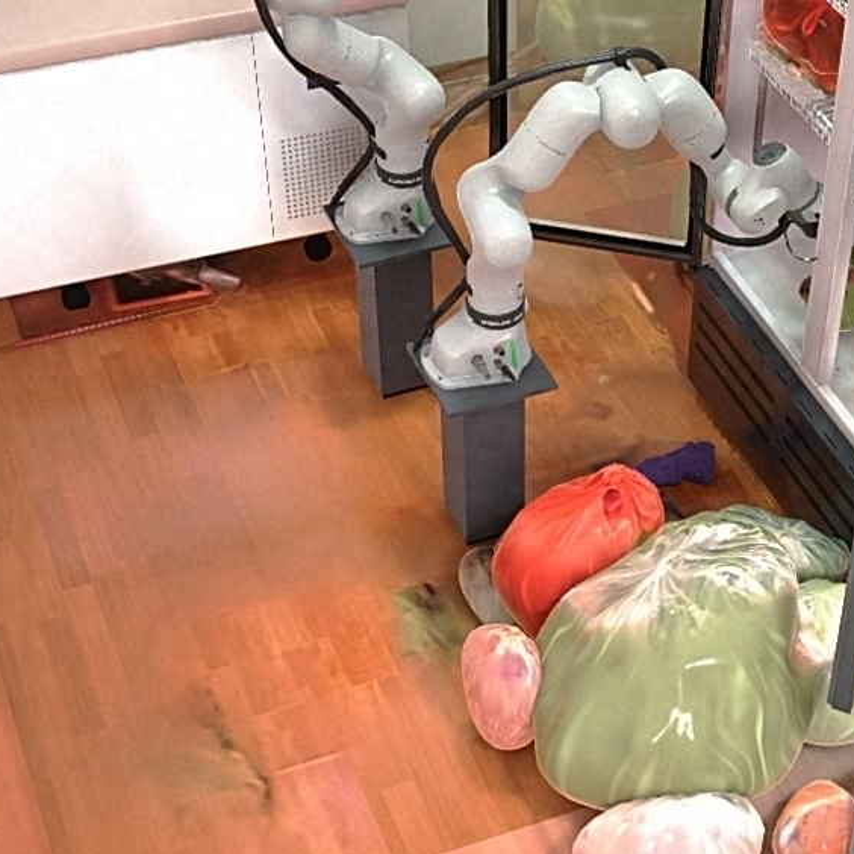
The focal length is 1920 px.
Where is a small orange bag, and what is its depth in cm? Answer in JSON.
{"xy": [830, 812], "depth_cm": 349.7}
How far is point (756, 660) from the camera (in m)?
3.431
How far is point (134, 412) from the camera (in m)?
4.441
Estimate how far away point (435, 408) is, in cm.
447.0
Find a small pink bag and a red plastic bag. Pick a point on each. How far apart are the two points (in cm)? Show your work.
Small pink bag: at (492, 656), depth ≈ 359.6 cm
Red plastic bag: at (532, 585), depth ≈ 369.2 cm
Difference in the image plane ≈ 15.1 cm
Depth difference = 369.2 - 359.6 = 9.6 cm
Total distance = √(difference in the image plane² + depth difference²) = √(15.1² + 9.6²) = 17.9 cm
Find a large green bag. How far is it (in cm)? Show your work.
Location: (694, 607)
Opposite edges: (540, 670), (826, 648)
Size in pixels = √((826 - 540)² + (670 - 648)²) = 287 px
True size ≈ 53.2 cm
Distance from the camera = focal length · true size / size in pixels = 1920 · 53.2 / 287 = 355.9 cm
